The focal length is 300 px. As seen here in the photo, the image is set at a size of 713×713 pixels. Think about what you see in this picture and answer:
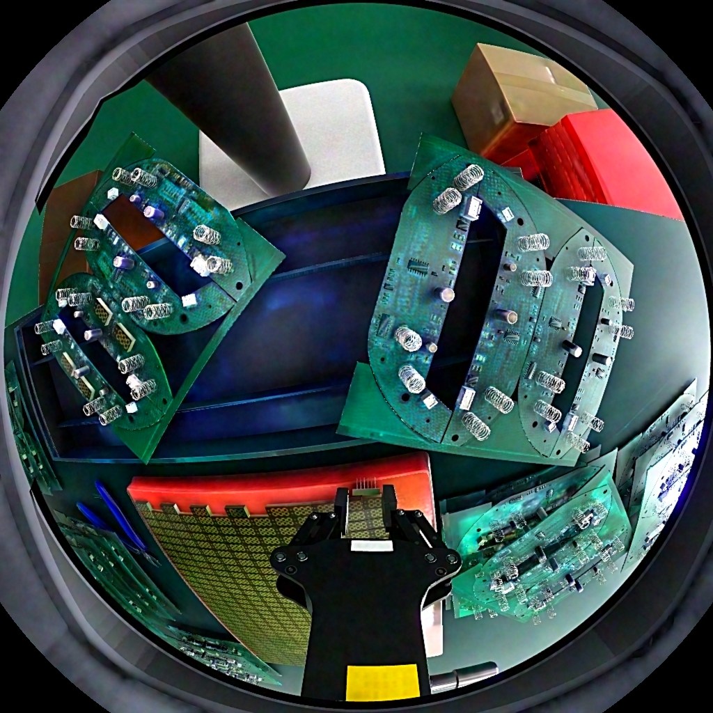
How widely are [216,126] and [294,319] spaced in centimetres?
32.3

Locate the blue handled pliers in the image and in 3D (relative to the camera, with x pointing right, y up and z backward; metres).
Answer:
[90, 516], at (-0.359, -0.215, -0.246)

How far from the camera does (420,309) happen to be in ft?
0.48

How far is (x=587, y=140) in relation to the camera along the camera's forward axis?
348 mm

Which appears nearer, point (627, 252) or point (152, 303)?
point (152, 303)

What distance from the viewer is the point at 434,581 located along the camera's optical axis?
101 millimetres

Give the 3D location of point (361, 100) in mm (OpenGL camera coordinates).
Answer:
(13, 650, -562)

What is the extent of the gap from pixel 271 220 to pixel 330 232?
0.136ft

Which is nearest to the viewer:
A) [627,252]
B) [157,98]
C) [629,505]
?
[627,252]

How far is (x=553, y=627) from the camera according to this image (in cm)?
30.1

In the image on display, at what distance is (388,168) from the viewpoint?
0.83m

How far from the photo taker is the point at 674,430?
0.18 meters

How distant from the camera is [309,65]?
73.5cm

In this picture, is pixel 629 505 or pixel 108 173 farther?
pixel 629 505

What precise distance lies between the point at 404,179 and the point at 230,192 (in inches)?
25.89

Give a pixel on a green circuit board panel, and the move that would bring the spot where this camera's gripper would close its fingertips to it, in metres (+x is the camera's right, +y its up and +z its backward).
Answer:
[533, 323], offset (0.099, 0.112, 0.030)

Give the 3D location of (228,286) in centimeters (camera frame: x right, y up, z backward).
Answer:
(-7.4, 4.0, -15.7)

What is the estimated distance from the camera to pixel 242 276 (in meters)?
0.16

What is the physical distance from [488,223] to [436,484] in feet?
0.65
